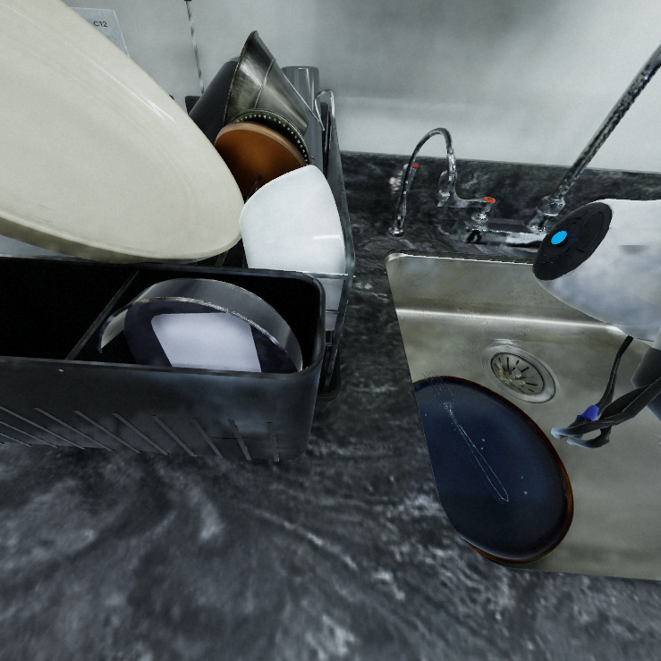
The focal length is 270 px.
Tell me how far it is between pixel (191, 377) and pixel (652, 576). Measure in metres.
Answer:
0.515m
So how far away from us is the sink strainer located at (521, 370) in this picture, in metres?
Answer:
0.533m
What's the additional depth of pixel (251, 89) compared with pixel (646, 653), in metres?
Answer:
0.048m
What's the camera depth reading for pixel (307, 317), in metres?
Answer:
0.149m
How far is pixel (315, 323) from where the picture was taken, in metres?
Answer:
0.143m
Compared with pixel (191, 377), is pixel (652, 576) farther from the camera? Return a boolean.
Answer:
true
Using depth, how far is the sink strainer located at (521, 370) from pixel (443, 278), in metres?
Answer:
0.224m
